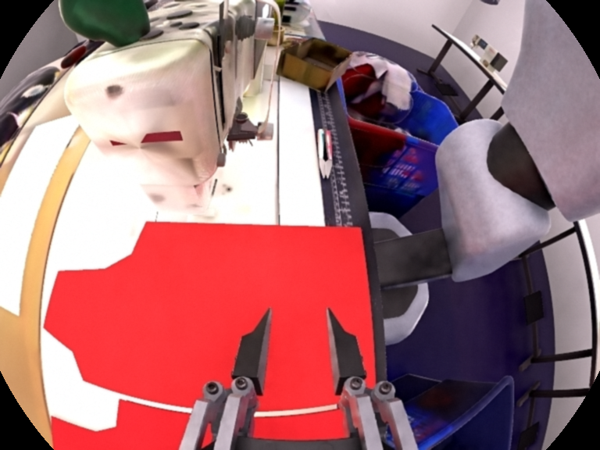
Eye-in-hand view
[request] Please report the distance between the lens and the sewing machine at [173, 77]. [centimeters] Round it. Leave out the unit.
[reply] 7
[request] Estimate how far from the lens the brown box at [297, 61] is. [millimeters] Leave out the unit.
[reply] 373
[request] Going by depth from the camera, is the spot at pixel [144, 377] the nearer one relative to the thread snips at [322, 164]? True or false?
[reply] true
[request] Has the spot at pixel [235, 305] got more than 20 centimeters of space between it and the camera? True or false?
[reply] true
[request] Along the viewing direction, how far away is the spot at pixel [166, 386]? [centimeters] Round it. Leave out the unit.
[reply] 18
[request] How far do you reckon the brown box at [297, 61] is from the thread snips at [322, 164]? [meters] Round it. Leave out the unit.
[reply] 0.24
